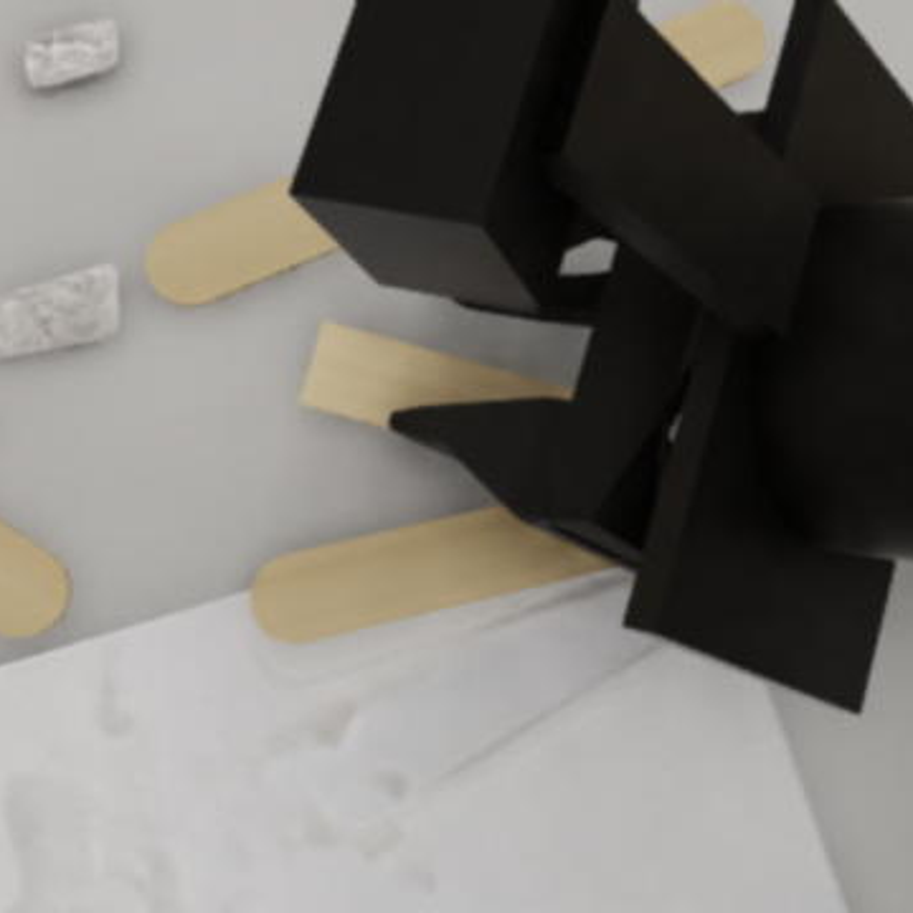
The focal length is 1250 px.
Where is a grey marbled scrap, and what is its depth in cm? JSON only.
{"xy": [64, 308], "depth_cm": 26.5}
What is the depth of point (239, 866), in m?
0.259
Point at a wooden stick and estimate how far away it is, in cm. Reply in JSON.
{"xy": [285, 229], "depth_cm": 27.5}
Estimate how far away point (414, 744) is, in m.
0.267
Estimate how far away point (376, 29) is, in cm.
13.3
